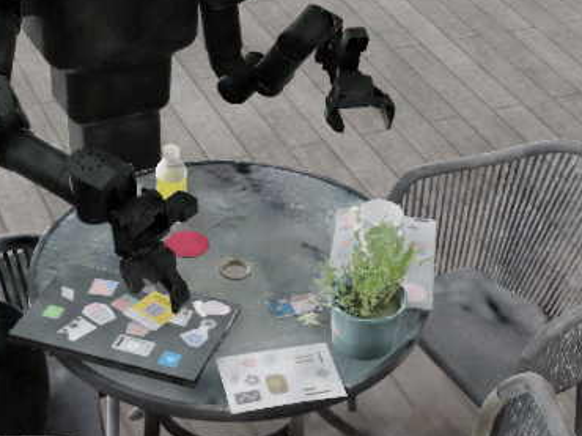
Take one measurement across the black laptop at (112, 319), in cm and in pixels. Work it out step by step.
Physical span: about 35.3 cm
Edge pixels: (36, 300), (220, 347)
Span in the image = sqrt((220 - 36)^2 + (347 - 300)^2) = 190 px
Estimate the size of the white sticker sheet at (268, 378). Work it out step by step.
Physical span: about 20.7 cm
Edge pixels: (223, 386), (336, 368)
Span in the image = sqrt((336 - 223)^2 + (386 - 368)^2) = 114 px
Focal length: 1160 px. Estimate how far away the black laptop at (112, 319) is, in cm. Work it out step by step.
Depth = focal length * physical span / span in the image = 1160 * 35.3 / 190 = 215.5 cm
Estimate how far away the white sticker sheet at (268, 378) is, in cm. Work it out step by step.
Depth = focal length * physical span / span in the image = 1160 * 20.7 / 114 = 210.6 cm
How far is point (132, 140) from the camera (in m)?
2.58
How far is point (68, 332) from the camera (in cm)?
207.5
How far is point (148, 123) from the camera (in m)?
2.58
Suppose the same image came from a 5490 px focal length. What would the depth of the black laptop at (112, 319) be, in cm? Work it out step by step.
Depth = focal length * physical span / span in the image = 5490 * 35.3 / 190 = 1020.0 cm
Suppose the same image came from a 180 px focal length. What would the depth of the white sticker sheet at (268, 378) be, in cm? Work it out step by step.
Depth = focal length * physical span / span in the image = 180 * 20.7 / 114 = 32.7 cm
